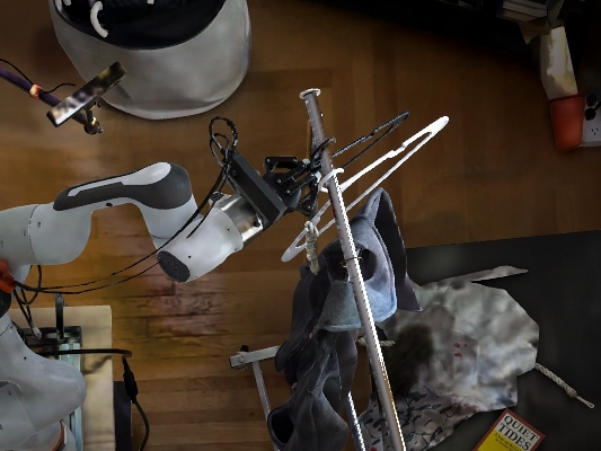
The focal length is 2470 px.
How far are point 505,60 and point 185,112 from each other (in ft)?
2.67

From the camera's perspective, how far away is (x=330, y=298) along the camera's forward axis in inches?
171.45

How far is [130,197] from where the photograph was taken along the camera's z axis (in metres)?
4.32

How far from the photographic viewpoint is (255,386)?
5904mm

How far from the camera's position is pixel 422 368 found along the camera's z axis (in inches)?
211.44

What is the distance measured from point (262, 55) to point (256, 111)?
149mm

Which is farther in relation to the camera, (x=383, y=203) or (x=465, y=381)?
(x=465, y=381)

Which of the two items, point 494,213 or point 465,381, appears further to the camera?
point 494,213

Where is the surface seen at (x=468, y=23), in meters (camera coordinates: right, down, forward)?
(0.420, -0.506, 6.174)

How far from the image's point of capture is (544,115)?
6122 mm

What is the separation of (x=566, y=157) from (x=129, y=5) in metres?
1.15

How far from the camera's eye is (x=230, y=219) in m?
4.30

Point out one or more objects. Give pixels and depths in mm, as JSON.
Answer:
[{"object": "black hanger", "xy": [397, 121], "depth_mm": 4560}, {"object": "white hanger", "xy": [442, 121], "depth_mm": 4467}, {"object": "clothes rack", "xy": [382, 383], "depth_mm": 4208}]

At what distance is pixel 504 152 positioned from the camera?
609.1 cm

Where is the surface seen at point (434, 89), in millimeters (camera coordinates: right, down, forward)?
(334, -338, 6144)

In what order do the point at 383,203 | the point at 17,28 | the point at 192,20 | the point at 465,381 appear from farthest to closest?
1. the point at 17,28
2. the point at 192,20
3. the point at 465,381
4. the point at 383,203

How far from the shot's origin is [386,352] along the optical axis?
5.45 m

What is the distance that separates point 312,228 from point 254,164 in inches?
63.12
